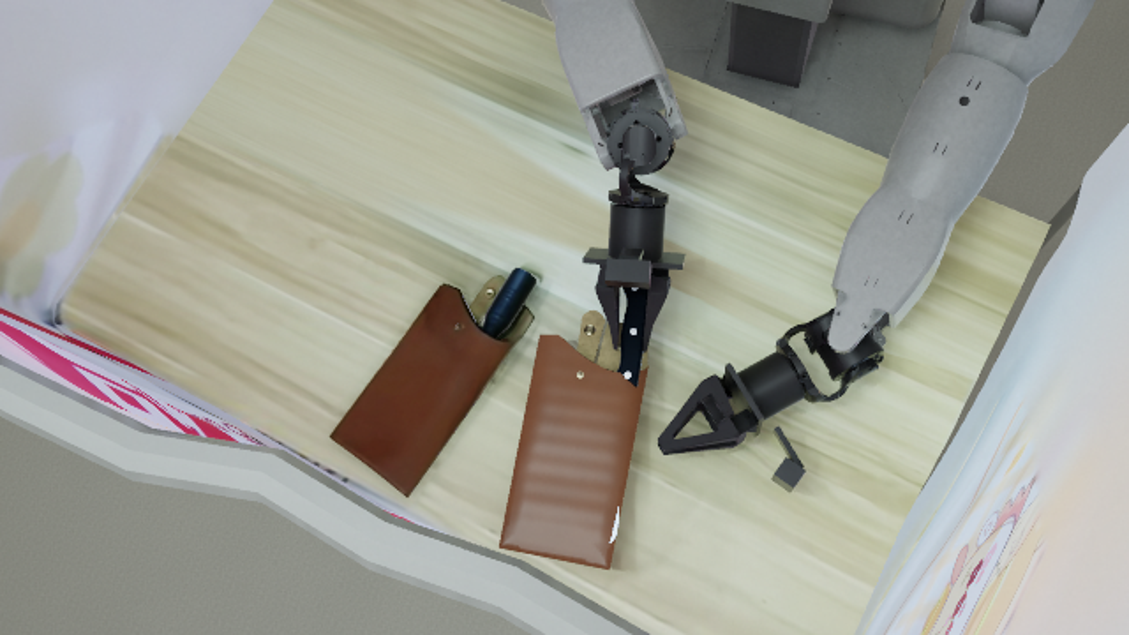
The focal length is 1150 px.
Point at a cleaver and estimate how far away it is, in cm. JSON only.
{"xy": [508, 293], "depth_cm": 129.9}
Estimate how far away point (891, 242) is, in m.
1.156
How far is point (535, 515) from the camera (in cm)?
118.0
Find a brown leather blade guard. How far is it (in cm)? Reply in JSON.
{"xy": [570, 404], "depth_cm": 120.3}
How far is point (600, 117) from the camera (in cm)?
119.0
